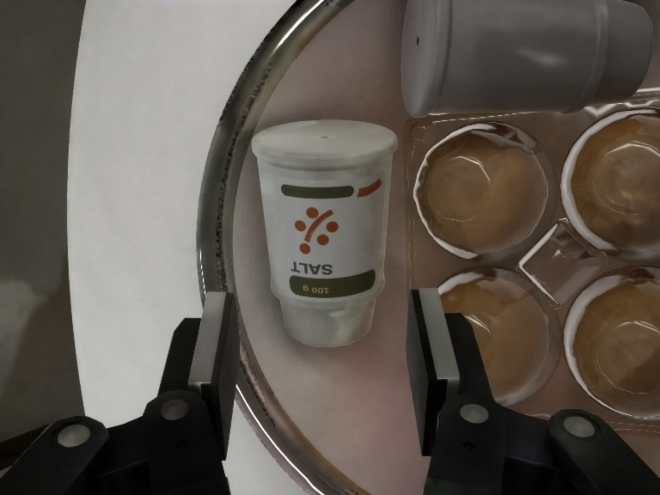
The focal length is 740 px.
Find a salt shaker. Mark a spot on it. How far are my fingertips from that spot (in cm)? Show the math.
Where the fingertips would meet: pixel (325, 310), depth ≈ 18.4 cm
Salt shaker: pixel (341, 206), depth ≈ 21.5 cm
Ahead = object depth - fingertip depth = 21.5 - 18.4 = 3.1 cm
Right of the fingertips ≈ 0.5 cm
Down from the fingertips ≈ -2.8 cm
Total distance = √(ahead² + right² + down²) = √(3.1² + 0.5² + (-2.8)²) = 4.2 cm
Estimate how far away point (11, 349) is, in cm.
124.6
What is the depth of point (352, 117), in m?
0.267
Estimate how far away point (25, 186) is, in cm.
124.5
